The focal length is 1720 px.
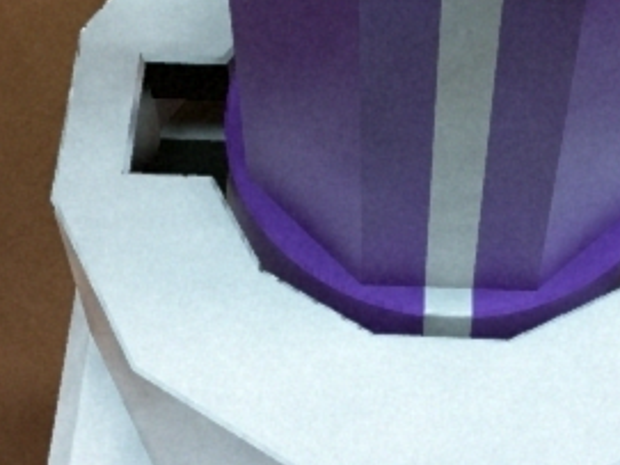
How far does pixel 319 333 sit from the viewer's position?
110 mm

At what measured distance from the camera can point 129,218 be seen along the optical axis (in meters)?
0.115

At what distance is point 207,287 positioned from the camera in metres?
0.112

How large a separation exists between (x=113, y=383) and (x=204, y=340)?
0.075 feet

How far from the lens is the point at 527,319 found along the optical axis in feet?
0.365

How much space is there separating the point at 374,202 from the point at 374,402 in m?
0.014

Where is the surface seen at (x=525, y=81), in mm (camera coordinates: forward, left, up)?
(90, -11, 8)

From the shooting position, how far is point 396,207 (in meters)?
0.102

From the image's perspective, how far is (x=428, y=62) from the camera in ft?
0.293

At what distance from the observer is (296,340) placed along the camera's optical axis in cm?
11.0

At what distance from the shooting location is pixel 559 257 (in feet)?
0.357

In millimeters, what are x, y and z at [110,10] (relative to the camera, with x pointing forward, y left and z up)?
(124, 14, 16)

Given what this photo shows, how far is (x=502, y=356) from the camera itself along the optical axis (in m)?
0.109

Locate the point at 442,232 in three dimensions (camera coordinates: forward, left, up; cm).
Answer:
(10.4, -0.8, 0.0)
